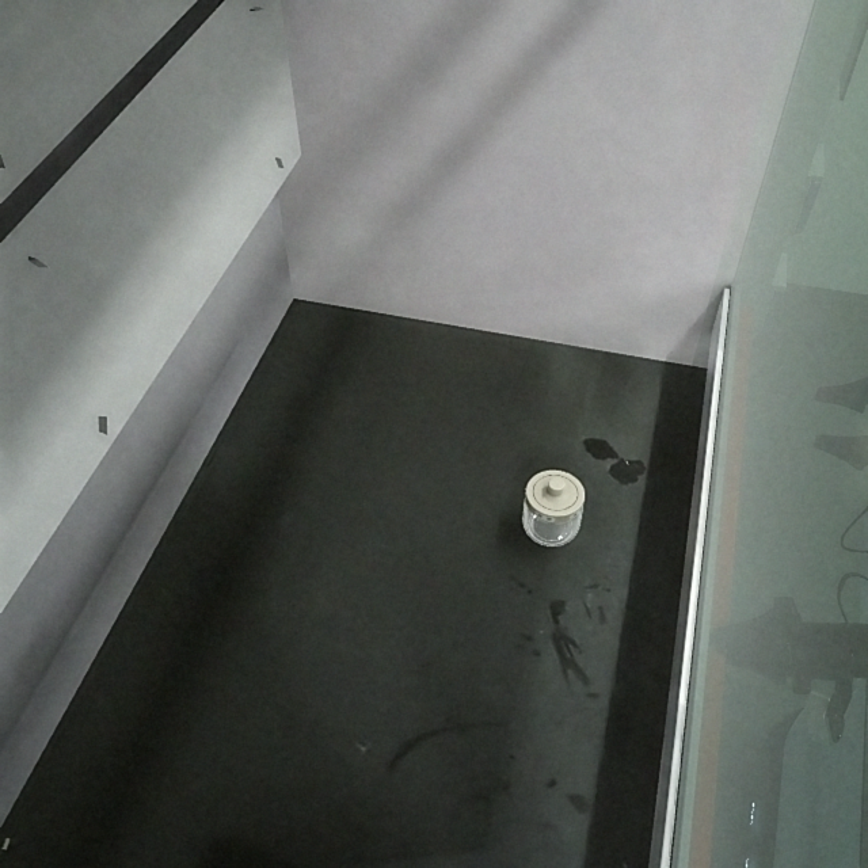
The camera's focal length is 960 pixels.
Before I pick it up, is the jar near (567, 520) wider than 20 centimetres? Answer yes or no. No.
